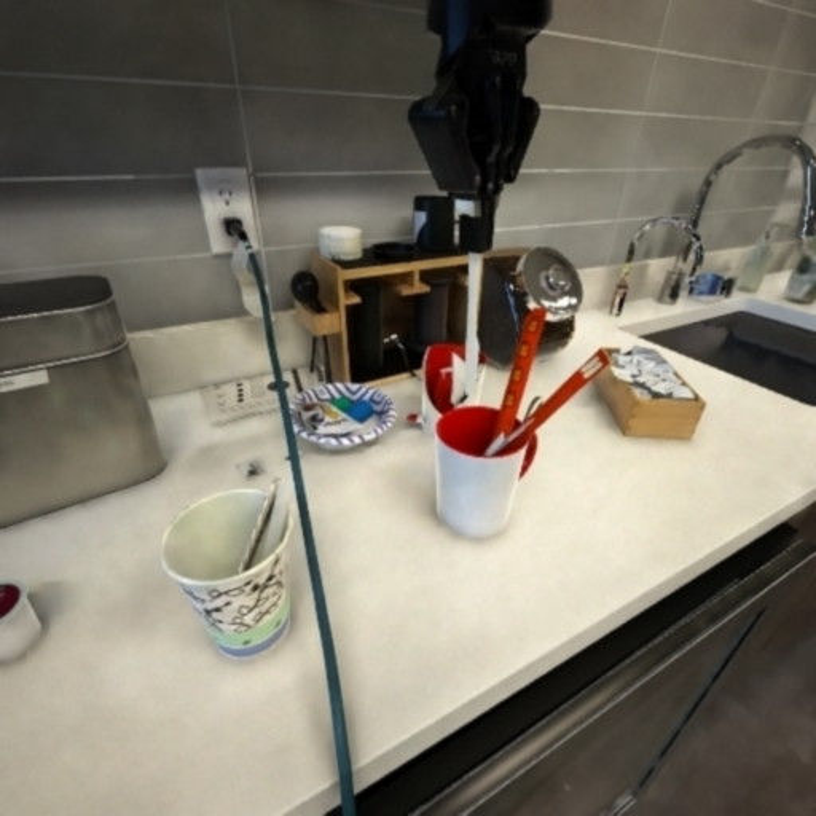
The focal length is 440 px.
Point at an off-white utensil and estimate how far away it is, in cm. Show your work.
Location: (472, 311)
Edge pixels: (471, 393), (474, 253)
Size in the image = sqrt((474 - 471)^2 + (393 - 253)^2) = 140 px
Real size ≈ 12.3 cm
Depth = focal length * real size / size in the image = 440 * 12.3 / 140 = 38.7 cm
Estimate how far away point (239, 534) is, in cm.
36.9
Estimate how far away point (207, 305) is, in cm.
69.4
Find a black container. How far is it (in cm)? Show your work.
Location: (442, 217)
Edge pixels: (413, 224), (454, 224)
Size in the image = 454 - 413 = 41 px
Real size ≈ 6.5 cm
Depth = focal length * real size / size in the image = 440 * 6.5 / 41 = 69.8 cm
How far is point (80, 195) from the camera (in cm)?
56.2
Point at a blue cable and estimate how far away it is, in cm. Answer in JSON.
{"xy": [246, 279], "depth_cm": 63.6}
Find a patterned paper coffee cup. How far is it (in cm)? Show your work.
Location: (185, 545)
Edge pixels: (199, 500), (288, 627)
Size in the image = sqrt((288 - 199)^2 + (627 - 500)^2) = 155 px
Real size ≈ 12.7 cm
Depth = focal length * real size / size in the image = 440 * 12.7 / 155 = 36.1 cm
